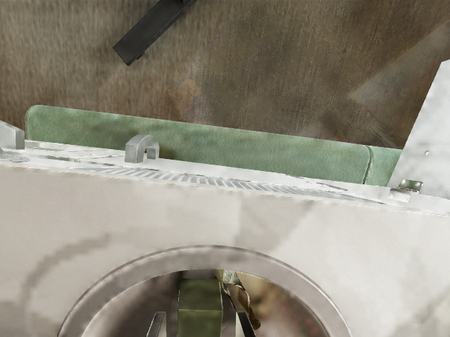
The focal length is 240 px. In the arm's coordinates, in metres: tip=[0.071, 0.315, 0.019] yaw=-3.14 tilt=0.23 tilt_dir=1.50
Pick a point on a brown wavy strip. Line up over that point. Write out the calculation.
Brown wavy strip: pixel (229, 274)
Going straight down, the gripper lands at: (201, 320)
Gap right in the picture ≈ 0.019 m
Gap up in the picture ≈ 0.026 m
Picture right, in the arm's axes = (cos(yaw), sin(yaw)) = (cos(-3.14), sin(-3.14)) = (-1.000, -0.002)
Picture up, in the arm's axes = (-sin(yaw), cos(yaw)) = (0.002, -1.000)
Move = gap right × picture right + gap up × picture up = 0.019 × (-1.000, -0.002) + 0.026 × (0.002, -1.000) = (-0.019, -0.026) m
Goal = tip + move = (0.071, 0.315) + (-0.019, -0.026) = (0.052, 0.289) m
Length of the move = √((-0.019)² + (-0.026)²) = 0.032 m
Lined up to begin with (within 0.02 m)? 0.032 ≥ 0.02, so no
